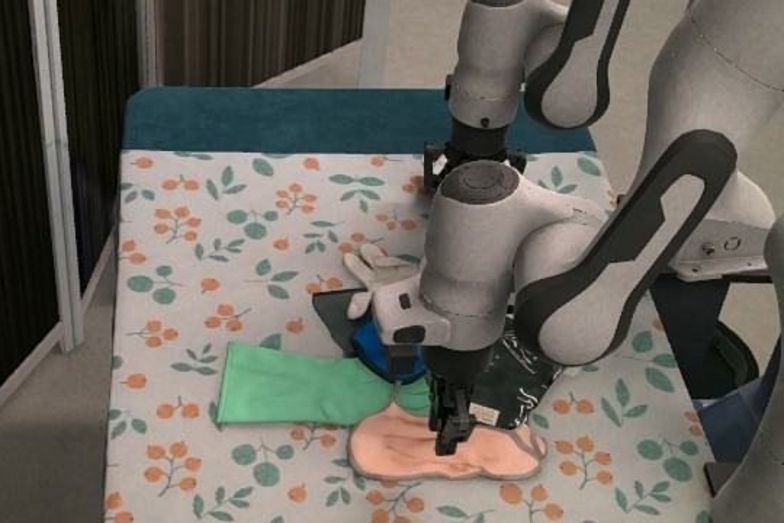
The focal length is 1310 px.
[request] Length of the green rubber glove at (276, 394) (longest side)? Round it.
[reply] 20 cm.
